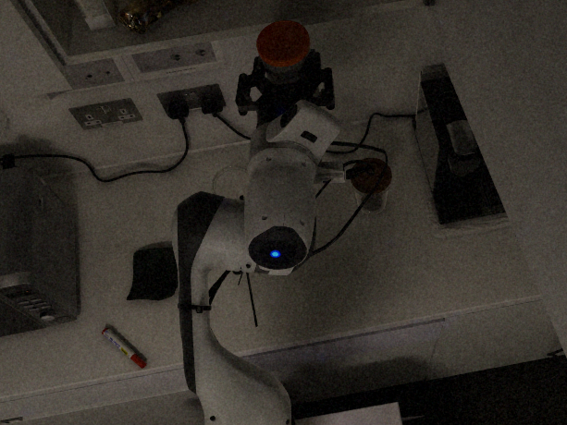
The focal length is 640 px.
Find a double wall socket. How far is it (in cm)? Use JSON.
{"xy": [93, 117], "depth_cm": 151.6}
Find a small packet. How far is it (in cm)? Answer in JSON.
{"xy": [98, 9], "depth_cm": 96.8}
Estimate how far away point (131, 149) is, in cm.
165.7
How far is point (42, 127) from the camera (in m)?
1.519
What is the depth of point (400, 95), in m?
1.658
